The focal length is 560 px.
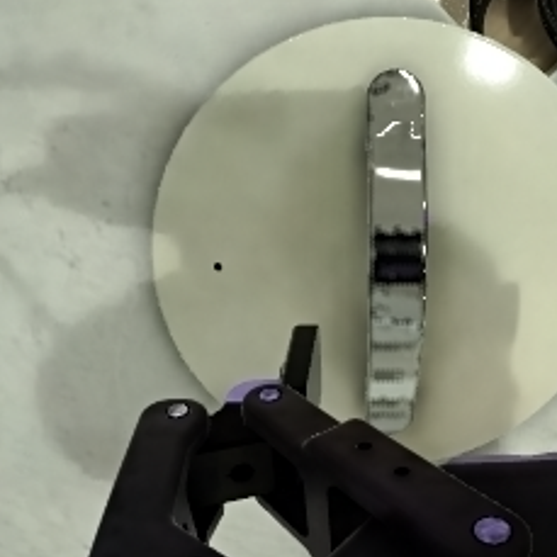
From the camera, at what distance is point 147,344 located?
0.905 ft

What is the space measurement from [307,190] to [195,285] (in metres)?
0.065

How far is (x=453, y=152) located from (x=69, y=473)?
10.92 inches

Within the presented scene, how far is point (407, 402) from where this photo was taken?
245 millimetres

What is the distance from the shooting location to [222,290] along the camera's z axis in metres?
0.246

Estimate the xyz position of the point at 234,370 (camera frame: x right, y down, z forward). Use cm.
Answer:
(-2.1, 4.3, 25.9)

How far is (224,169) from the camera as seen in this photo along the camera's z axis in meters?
0.229

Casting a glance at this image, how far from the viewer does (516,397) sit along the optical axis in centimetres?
24.7

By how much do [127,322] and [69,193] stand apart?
0.069 m

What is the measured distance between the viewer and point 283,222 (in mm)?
233

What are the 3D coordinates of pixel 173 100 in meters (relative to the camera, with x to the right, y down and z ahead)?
(-0.047, -0.077, 0.235)

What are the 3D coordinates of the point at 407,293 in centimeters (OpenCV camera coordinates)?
(4.7, 0.5, 20.3)

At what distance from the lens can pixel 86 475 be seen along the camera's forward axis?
31.2cm

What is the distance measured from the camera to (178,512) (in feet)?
0.287

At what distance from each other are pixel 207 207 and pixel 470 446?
17.1cm

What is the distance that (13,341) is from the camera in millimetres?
286
